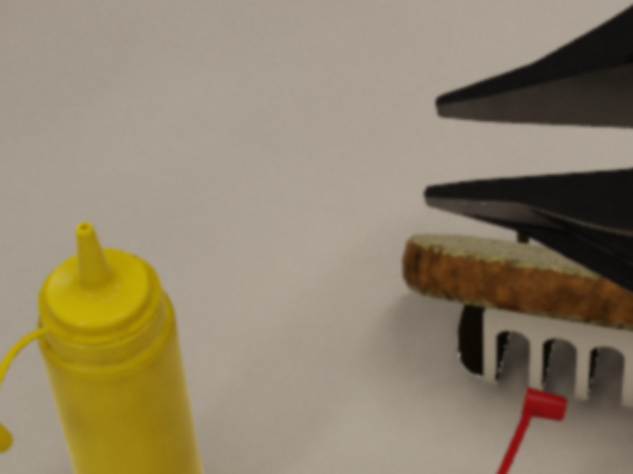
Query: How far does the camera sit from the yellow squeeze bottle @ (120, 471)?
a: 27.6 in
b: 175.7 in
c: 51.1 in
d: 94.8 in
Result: a
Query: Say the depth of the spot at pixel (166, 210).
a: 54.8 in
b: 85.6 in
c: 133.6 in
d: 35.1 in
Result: d
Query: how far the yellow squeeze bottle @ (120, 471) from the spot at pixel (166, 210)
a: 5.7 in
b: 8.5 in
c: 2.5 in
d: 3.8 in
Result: b
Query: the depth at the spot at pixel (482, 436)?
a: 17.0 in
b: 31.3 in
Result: b
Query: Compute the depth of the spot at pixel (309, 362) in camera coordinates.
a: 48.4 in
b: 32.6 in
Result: b
